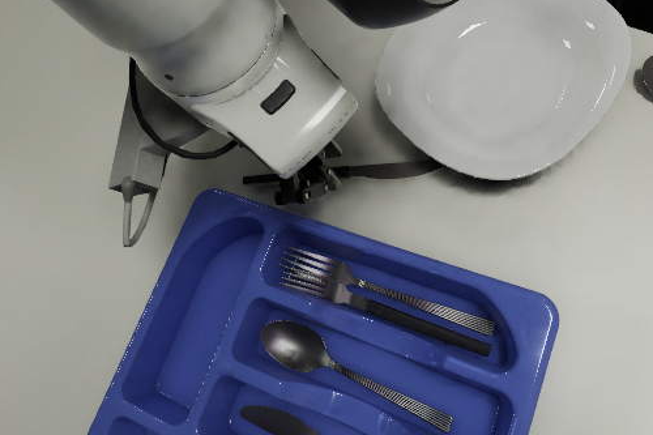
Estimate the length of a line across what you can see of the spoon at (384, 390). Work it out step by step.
Actual span ≈ 18.5 cm
Endpoints: (262, 329), (451, 424)
Span in pixels = √((451 - 262)² + (424 - 329)²) = 212 px
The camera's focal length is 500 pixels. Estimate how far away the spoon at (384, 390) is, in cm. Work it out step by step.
Distance = focal length × actual span / span in pixels = 500 × 18.5 / 212 = 43.6 cm
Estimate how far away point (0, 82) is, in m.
0.68
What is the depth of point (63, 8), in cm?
21.8
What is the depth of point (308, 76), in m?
0.28
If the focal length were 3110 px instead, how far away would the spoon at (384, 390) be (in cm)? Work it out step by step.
Distance = focal length × actual span / span in pixels = 3110 × 18.5 / 212 = 271.4 cm
